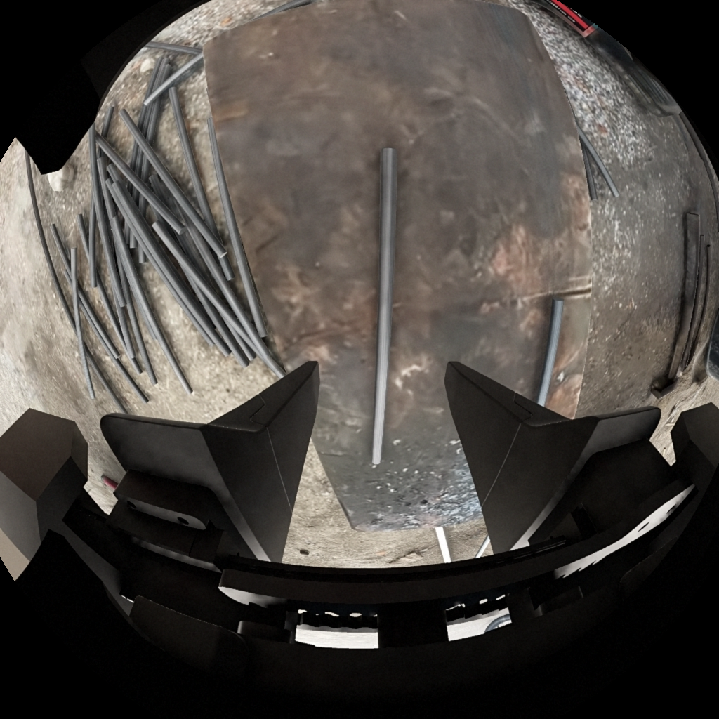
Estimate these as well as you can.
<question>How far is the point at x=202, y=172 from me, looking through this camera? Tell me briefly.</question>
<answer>It's 132 mm away.</answer>
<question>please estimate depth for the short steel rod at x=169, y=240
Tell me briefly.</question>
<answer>It's roughly 137 mm from the lens.</answer>
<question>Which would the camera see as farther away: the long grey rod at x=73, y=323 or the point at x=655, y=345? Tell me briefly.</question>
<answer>The point at x=655, y=345 is more distant.</answer>
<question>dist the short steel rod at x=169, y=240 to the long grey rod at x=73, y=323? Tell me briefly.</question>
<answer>About 160 mm, straight-line.</answer>
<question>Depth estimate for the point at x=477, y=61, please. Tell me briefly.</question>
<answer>Looks like 61 mm.</answer>
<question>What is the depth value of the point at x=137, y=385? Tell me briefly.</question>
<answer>Somewhere near 202 mm.</answer>
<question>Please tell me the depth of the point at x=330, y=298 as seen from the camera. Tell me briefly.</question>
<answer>I'd say 114 mm.</answer>
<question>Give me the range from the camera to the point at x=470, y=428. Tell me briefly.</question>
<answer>Roughly 87 mm.</answer>
